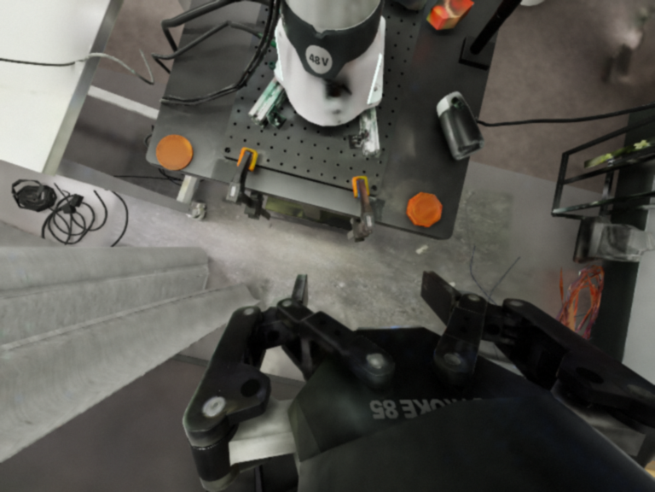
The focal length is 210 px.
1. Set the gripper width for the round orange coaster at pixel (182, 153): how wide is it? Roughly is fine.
around 3 inches
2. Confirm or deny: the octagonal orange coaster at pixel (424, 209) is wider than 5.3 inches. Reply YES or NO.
NO
